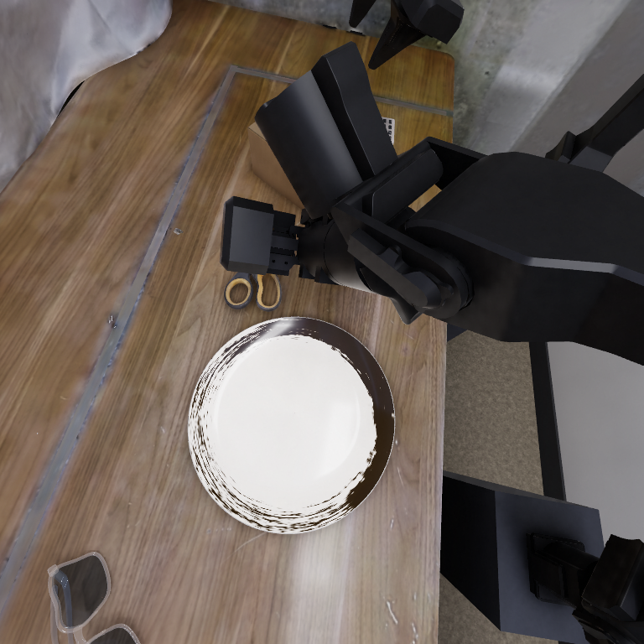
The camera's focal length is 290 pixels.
- What depth would a depth sensor at the camera report for the spot at (x=141, y=78)?
- 59.0 cm
- I'd like the distance from the camera to the sunglasses at pixel (x=66, y=585).
- 29.3 cm
- quick check: the white plate at pixel (x=274, y=437) or the spot at (x=495, y=36) closer to cam?
- the white plate at pixel (x=274, y=437)
- Does the spot at (x=158, y=531) appear deeper in the image than the spot at (x=369, y=322)?
- no
- Along the viewing direction, how far away is the spot at (x=182, y=18)?
- 67.1 cm
- How much distance separates the camera from the spot at (x=238, y=135)?
- 55.8 cm
